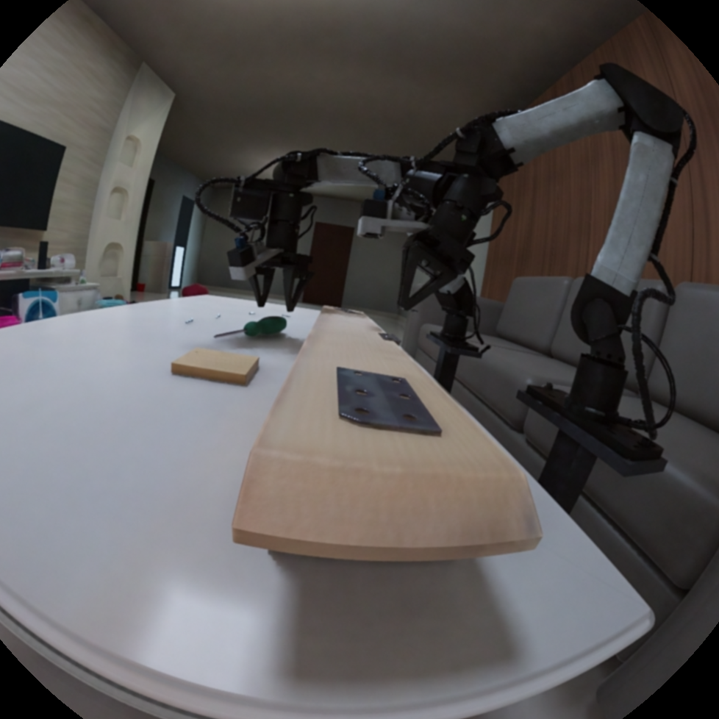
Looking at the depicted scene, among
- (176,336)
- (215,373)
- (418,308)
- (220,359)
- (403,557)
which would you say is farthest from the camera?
(418,308)

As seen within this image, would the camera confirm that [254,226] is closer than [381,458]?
No

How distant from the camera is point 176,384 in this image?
250mm

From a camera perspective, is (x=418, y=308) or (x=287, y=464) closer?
(x=287, y=464)

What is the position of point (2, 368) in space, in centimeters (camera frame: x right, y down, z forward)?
(-34.6, 1.2, 15.9)

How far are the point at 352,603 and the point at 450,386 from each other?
72.8 cm

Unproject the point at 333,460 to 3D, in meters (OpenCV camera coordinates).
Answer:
(-0.007, 0.026, 0.077)

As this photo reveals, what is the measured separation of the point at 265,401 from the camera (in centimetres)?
25.9

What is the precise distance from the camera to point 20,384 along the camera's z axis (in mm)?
152

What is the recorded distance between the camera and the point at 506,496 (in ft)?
0.248

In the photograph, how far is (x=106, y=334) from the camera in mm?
346

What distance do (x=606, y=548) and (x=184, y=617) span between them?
2.108ft

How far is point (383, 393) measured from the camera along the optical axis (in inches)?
5.12

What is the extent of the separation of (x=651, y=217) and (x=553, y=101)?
192mm

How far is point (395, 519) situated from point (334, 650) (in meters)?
0.057

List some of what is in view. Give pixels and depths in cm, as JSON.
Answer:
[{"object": "small light wooden block", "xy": [218, 365], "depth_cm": 29.3}, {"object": "green screwdriver", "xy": [268, 321], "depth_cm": 52.9}, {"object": "long light wooden plank", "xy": [360, 508], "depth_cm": 6.8}]

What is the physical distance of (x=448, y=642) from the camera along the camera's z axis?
0.074m

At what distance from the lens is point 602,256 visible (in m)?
0.244
